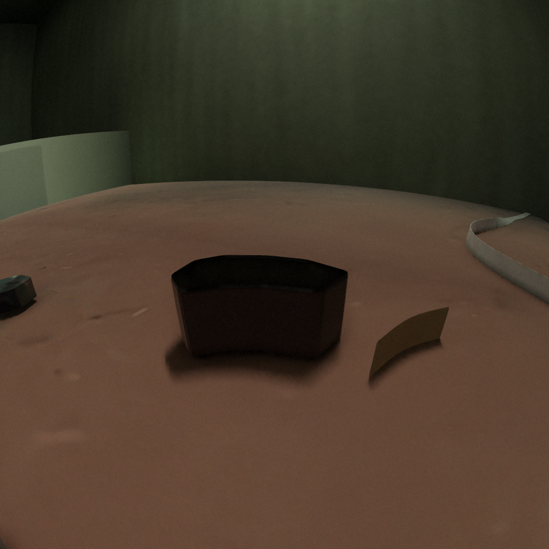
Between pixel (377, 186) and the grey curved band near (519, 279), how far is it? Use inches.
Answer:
29.7
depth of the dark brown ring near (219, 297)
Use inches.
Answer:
3.2
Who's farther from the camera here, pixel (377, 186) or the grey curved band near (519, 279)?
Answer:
pixel (377, 186)
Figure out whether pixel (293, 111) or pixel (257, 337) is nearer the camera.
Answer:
pixel (257, 337)
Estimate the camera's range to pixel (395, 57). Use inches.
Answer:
24.4
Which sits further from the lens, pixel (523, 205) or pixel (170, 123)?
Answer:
pixel (170, 123)
